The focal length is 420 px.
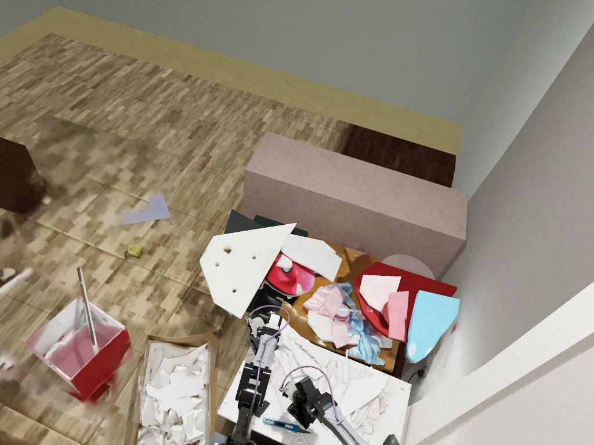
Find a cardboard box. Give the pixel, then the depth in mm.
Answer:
(215,345), 2204 mm

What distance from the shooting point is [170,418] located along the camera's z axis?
1.934 meters

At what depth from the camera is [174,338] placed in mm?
2071

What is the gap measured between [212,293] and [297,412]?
2.078 ft

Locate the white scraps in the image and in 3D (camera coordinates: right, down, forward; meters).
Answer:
[201,417], at (-0.448, 0.917, 1.951)

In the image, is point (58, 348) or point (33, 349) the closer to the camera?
point (33, 349)

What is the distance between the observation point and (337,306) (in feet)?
6.480

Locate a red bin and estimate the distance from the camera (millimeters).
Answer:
[75, 348], 2203 millimeters

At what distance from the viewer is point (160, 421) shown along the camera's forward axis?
1912 mm

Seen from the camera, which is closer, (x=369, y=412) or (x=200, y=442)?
(x=369, y=412)

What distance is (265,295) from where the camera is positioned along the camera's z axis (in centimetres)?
205.8

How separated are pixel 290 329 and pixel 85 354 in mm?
1153

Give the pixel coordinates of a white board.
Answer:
[250, 262]

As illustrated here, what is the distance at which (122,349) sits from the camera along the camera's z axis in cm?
207.4

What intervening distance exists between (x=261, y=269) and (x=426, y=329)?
79.2 cm

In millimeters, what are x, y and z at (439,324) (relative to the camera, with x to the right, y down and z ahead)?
(600, 427, 1743)

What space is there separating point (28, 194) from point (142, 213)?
2.314 ft

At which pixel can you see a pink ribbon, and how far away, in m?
[323, 295], 2.046 m

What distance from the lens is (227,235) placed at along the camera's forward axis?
6.617 ft

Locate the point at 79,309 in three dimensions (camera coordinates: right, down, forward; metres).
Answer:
(-1.091, 0.436, 2.087)

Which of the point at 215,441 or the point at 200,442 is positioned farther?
the point at 200,442

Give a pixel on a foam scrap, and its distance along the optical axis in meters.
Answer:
(189, 382), 1.989 meters

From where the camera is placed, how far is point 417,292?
1.852 m
